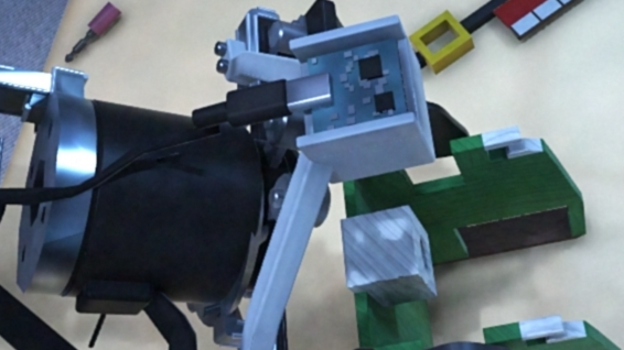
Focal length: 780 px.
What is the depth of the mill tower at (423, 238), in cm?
32.4
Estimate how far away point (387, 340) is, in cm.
31.9
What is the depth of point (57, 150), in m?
0.201
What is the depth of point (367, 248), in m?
0.300
